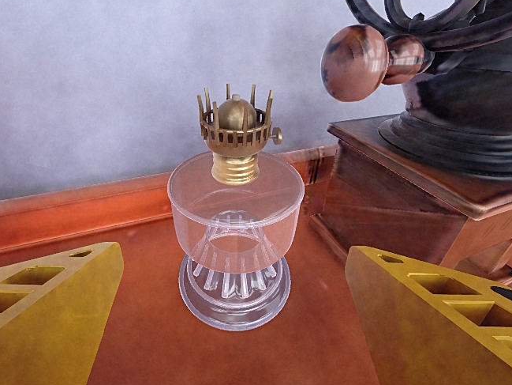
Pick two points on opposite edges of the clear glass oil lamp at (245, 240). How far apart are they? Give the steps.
Real size ≈ 5.5 cm
Edge pixels: (178, 240), (292, 241)
Apparent size = sqrt((292 - 178)^2 + (241 - 240)^2) = 114 px
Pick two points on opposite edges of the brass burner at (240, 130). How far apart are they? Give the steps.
Real size ≈ 4.0 cm
Edge pixels: (235, 94), (248, 182)
Apparent size = sqrt((248 - 235)^2 + (182 - 94)^2) = 89 px
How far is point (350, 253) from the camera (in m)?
0.092
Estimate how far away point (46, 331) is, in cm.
6.1
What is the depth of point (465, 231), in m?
0.113
